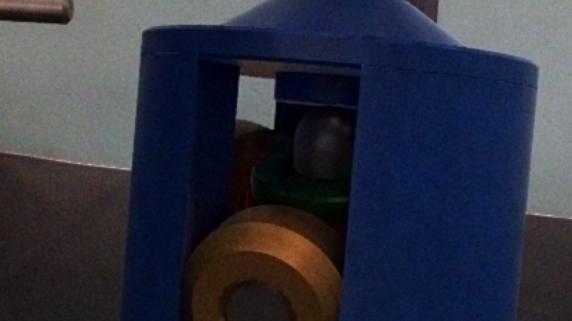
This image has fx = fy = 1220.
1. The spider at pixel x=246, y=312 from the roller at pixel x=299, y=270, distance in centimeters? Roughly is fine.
1 cm
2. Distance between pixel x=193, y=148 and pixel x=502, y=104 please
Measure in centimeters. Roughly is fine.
4 cm
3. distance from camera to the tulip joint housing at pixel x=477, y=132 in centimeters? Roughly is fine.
17 cm
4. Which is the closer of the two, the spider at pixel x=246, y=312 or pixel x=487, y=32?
the spider at pixel x=246, y=312
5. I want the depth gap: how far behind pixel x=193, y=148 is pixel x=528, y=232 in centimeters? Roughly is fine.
36 cm
